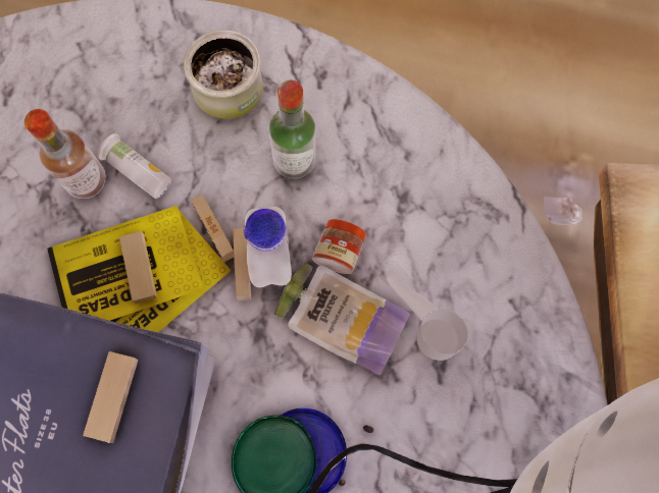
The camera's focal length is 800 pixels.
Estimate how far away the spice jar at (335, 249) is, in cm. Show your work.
Physical span ~ 4.5 cm
Edges: (318, 242), (357, 258)
Span in pixels = sqrt((357 - 318)**2 + (258 - 242)**2) = 42 px
Depth = focal length * physical span / span in pixels = 800 * 4.5 / 42 = 85.7 cm
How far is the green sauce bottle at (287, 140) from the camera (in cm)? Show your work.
Physical span ~ 4.8 cm
Edges: (270, 140), (315, 140)
Span in pixels = 315 - 270 = 45 px
Depth = focal length * physical span / span in pixels = 800 * 4.8 / 45 = 85.3 cm
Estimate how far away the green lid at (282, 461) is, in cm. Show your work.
Physical span ~ 8.6 cm
Edges: (231, 461), (317, 461)
Span in pixels = 317 - 231 = 86 px
Depth = focal length * physical span / span in pixels = 800 * 8.6 / 86 = 80.0 cm
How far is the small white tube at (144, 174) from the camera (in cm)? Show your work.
Physical span ~ 7.8 cm
Edges: (111, 148), (165, 190)
Span in pixels = sqrt((165 - 111)**2 + (190 - 148)**2) = 68 px
Depth = focal length * physical span / span in pixels = 800 * 7.8 / 68 = 91.8 cm
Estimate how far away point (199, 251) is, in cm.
89.6
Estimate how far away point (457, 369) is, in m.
0.837
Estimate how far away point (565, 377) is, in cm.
82.9
